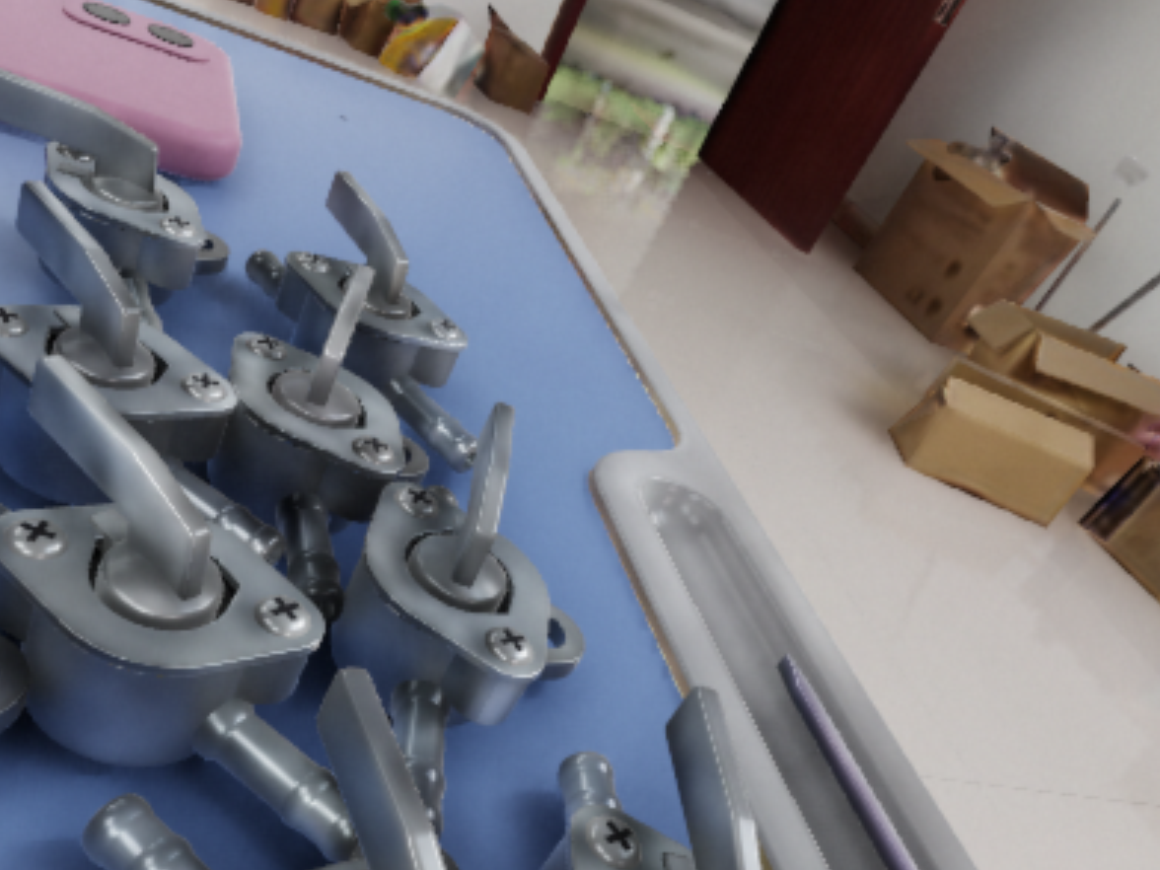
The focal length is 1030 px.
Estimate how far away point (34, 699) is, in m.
0.092
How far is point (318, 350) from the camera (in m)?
0.155
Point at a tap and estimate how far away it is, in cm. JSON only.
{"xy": [158, 584], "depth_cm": 9.1}
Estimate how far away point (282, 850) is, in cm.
9.5
